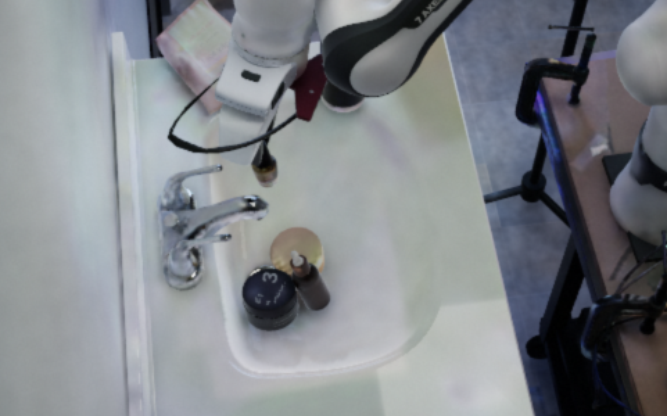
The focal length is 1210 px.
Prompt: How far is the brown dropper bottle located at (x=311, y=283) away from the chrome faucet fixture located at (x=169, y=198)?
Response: approx 0.7 ft

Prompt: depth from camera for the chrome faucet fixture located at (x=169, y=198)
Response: About 5.1 ft from the camera.

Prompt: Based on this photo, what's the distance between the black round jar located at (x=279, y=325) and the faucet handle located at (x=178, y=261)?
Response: About 0.6 ft apart.

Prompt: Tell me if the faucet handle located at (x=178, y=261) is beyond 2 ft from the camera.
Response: Yes.

